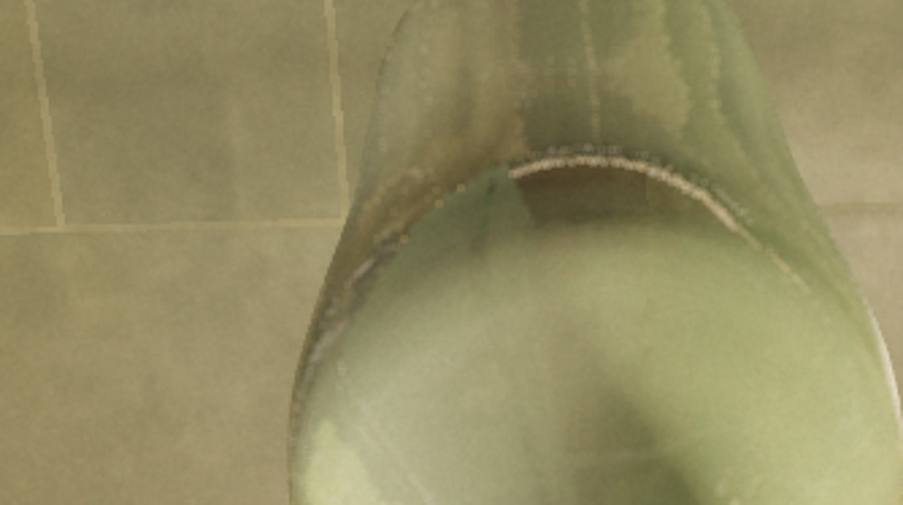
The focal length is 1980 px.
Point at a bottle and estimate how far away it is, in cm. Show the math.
Location: (515, 365)
Edge pixels: (297, 369), (894, 377)
Apparent size = sqrt((894 - 297)**2 + (377 - 369)**2) = 597 px
Actual size ~ 4.4 cm
Depth = focal length * actual size / apparent size = 1980 * 4.4 / 597 = 14.6 cm
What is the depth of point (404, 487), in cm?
13.6
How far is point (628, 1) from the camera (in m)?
0.201
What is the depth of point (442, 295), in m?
0.140
